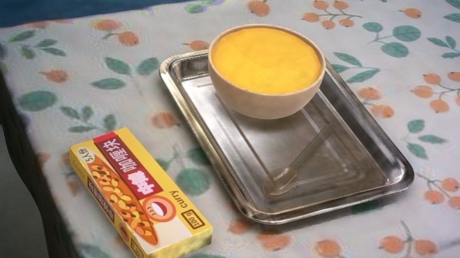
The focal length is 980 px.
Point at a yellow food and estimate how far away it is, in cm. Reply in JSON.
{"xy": [277, 51], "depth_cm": 99.1}
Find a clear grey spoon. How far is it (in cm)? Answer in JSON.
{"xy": [283, 177], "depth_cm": 91.6}
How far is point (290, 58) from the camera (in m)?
0.985
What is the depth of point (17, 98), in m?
0.970
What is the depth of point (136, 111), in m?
0.975
